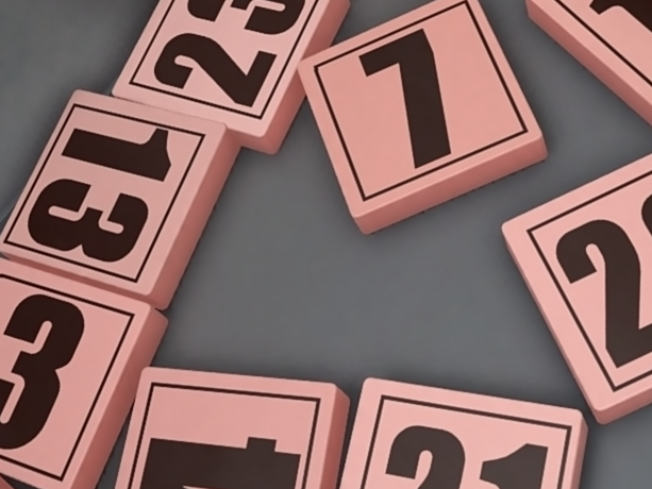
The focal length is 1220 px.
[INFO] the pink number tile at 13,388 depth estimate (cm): 18.3
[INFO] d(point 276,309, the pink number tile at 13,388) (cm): 4.1
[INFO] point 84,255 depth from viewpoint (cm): 18.9
